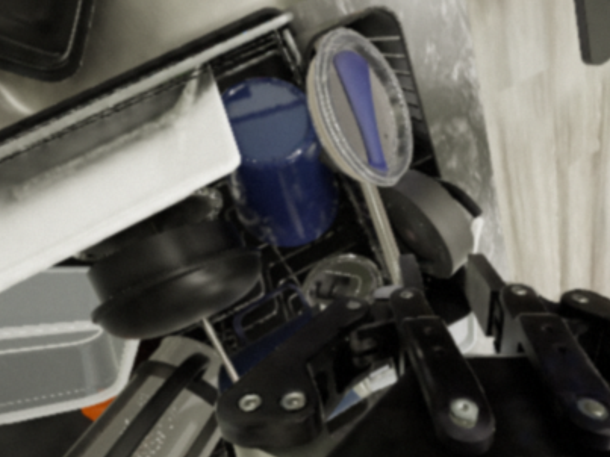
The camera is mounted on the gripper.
**Question:** the spot at pixel x=529, y=176 or the spot at pixel x=114, y=9 nearer to camera
**Answer:** spot at pixel x=114, y=9

**Question:** What's the range from the camera to the spot at pixel x=18, y=223 in inches? Round it. Number only.
**Answer:** 9

**Question:** From the camera, how far is the spot at pixel x=99, y=220 in inches? Round it. Number only.
**Answer:** 8

